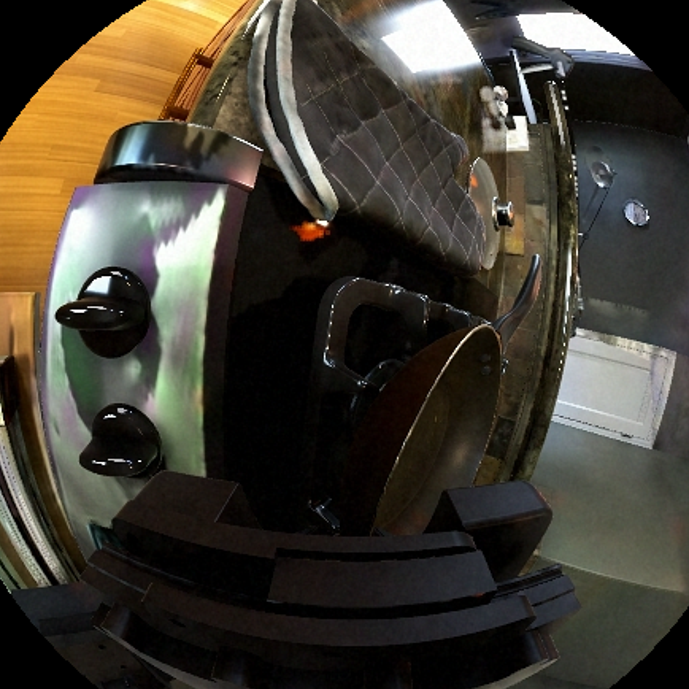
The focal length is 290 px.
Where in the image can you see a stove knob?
(121, 446)

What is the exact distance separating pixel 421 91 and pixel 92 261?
1.140ft

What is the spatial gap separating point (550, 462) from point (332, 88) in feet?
4.79

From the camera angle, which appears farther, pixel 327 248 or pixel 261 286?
pixel 327 248

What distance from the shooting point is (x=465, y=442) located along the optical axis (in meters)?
0.25

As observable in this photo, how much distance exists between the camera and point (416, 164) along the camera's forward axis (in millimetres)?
217

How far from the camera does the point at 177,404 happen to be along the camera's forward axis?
12.9cm

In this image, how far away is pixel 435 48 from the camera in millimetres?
235

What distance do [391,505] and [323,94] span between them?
30.4cm

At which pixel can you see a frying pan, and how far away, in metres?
(434, 402), 0.214 metres

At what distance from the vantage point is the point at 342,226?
19.0 centimetres

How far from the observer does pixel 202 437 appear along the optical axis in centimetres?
13.6

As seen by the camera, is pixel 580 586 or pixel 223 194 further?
pixel 580 586

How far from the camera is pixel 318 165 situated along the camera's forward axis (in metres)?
0.14

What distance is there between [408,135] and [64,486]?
382 mm

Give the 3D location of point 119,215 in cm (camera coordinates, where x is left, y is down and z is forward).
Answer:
(11.6, -6.8, 10.6)

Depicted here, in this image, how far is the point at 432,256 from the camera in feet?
0.81

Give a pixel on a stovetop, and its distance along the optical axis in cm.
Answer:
(318, 453), 17.3 cm

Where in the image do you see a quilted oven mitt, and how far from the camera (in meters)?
(364,145), 0.165 meters

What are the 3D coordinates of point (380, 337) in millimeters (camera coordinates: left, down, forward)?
(-31, -6, 247)

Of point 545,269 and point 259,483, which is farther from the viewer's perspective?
point 545,269
